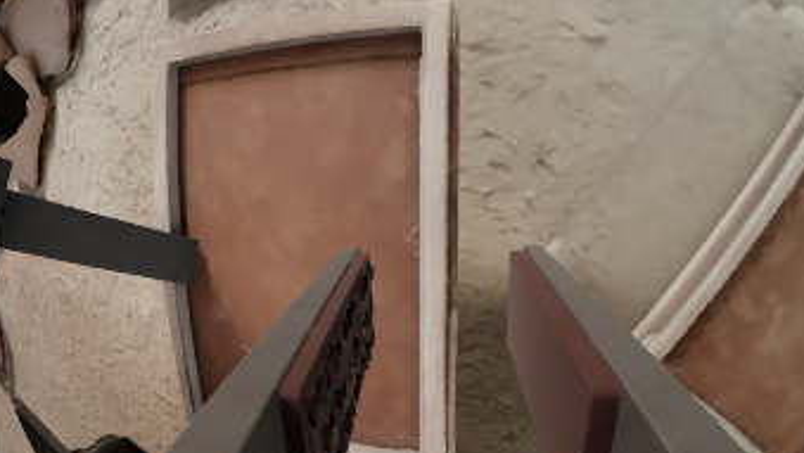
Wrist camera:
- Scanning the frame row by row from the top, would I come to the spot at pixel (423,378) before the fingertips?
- no
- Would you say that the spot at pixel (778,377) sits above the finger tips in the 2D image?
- no
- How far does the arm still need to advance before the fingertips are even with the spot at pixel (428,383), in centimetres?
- approx. 7.5 cm
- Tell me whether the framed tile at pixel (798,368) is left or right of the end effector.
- right
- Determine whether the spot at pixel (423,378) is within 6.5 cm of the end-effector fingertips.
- no
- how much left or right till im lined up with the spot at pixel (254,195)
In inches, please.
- left by 3.0 in
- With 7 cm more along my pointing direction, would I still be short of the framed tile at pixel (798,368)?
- yes
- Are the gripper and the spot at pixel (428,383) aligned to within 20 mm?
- no
